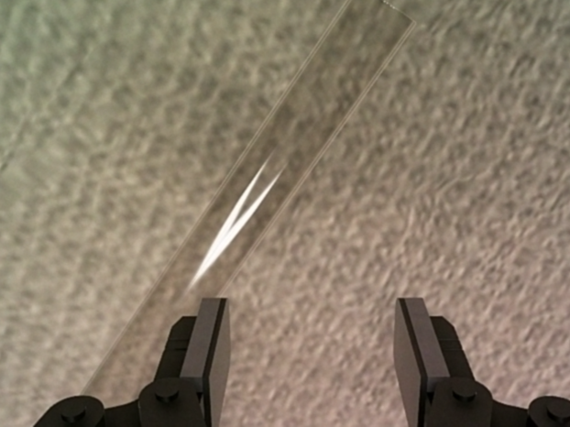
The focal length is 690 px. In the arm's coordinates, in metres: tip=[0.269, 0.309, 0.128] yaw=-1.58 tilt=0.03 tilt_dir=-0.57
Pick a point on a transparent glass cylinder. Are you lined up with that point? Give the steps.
Transparent glass cylinder: pixel (236, 236)
Where the gripper would land: (308, 262)
Offset right in the image ≈ -0.022 m
Offset up in the image ≈ 0.019 m
Image right, in the arm's axes = (cos(yaw), sin(yaw)) = (cos(-1.58), sin(-1.58)) = (-0.009, -1.000)
Image up, in the arm's axes = (-sin(yaw), cos(yaw)) = (1.000, -0.009)
Move = offset right × image right + offset up × image up = -0.022 × (-0.009, -1.000) + 0.019 × (1.000, -0.009) = (0.019, 0.022) m
New position = tip + move = (0.269, 0.309) + (0.019, 0.022) = (0.288, 0.331) m
Length of the move = √(0.019² + 0.022²) = 0.029 m
Lined up (within 0.02 m)? 0.029 ≥ 0.02, so no
